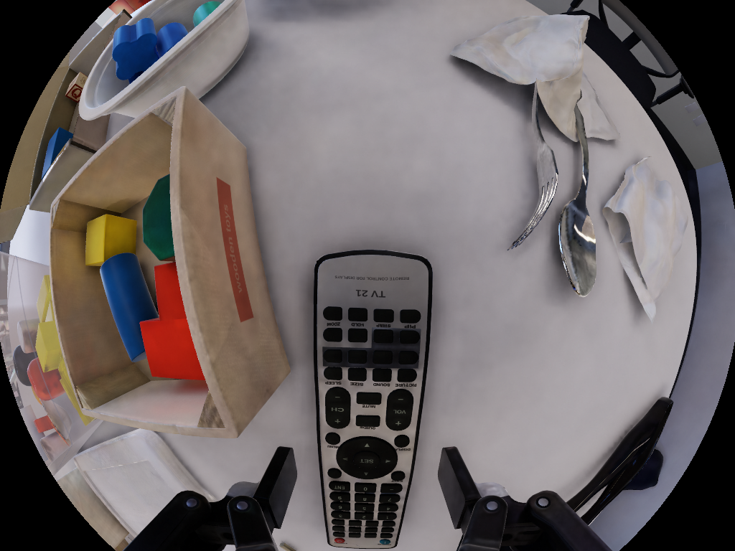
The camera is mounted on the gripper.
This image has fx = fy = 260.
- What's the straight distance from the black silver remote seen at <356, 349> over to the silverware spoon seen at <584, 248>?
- 5.8 in.
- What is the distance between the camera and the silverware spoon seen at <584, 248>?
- 4.7 in.
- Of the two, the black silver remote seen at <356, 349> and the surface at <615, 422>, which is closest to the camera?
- The black silver remote seen at <356, 349>.
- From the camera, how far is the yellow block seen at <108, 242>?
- 3.8 in.
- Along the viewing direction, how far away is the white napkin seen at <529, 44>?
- 3.9 in.
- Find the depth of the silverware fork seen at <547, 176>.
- 4.4 in.
